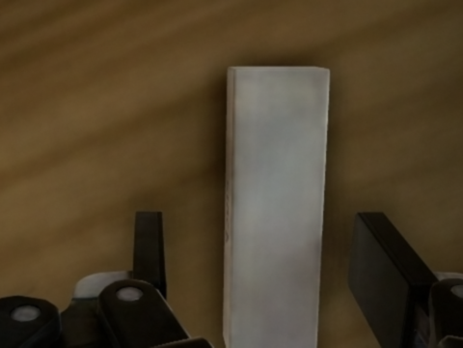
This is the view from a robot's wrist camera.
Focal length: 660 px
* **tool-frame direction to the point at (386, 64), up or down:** up
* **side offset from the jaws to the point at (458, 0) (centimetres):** right 5.3
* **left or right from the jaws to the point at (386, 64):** right
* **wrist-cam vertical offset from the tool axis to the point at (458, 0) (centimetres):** up 5.9
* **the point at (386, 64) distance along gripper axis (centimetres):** 1.7
